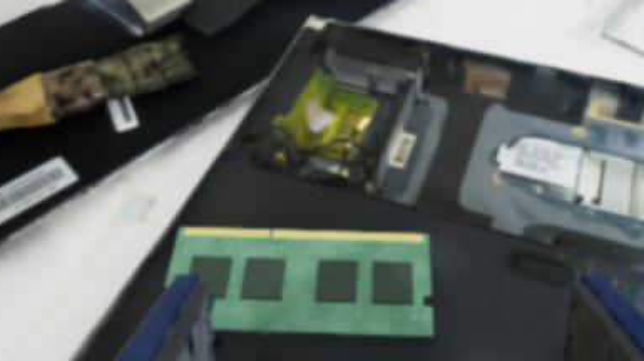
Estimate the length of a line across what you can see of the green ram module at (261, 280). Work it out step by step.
Real size ≈ 6.5 cm
Edge pixels: (167, 278), (431, 286)
Apparent size = √((431 - 167)² + (286 - 278)²) = 264 px
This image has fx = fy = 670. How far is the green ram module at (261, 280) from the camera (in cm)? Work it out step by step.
Distance from the camera = focal length × real size / apparent size = 670 × 6.5 / 264 = 16.5 cm
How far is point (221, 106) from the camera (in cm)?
24.9
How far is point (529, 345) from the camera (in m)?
0.154
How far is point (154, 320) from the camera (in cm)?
9.8
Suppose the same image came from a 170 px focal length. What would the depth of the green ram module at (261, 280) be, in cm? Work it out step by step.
Distance from the camera = focal length × real size / apparent size = 170 × 6.5 / 264 = 4.2 cm
